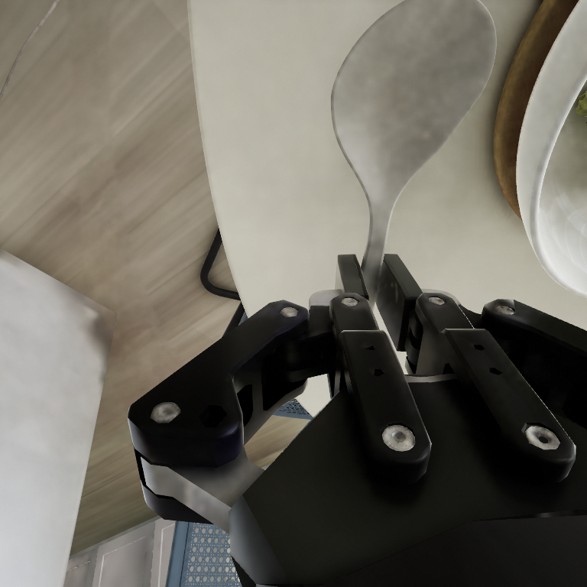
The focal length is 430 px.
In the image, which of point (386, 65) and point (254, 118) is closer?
point (386, 65)

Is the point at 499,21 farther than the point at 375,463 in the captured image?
Yes

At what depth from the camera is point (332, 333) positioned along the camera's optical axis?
4.90 inches

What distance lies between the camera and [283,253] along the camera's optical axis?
23.6cm

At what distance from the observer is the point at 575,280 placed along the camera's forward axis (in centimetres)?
19.1

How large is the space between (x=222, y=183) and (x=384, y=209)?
3.52 inches

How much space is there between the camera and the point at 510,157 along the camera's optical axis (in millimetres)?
201

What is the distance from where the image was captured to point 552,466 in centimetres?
7.2

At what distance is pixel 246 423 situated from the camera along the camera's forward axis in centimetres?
11.2

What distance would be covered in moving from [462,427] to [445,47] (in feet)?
0.293

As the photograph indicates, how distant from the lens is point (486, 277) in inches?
10.65

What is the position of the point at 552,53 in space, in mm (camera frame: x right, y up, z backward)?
(82, 76, -137)

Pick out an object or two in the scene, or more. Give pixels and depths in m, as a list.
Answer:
- chair [175,572]: 0.740 m
- silver spoon [424,46]: 0.106 m

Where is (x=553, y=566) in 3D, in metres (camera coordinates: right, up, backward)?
(0.023, -0.025, -0.039)

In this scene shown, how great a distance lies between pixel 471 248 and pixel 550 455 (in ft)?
0.643

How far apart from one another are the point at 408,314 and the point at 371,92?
67mm

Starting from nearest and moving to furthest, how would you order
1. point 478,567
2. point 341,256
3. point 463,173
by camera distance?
point 478,567
point 341,256
point 463,173

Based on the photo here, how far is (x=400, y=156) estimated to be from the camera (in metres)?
0.135
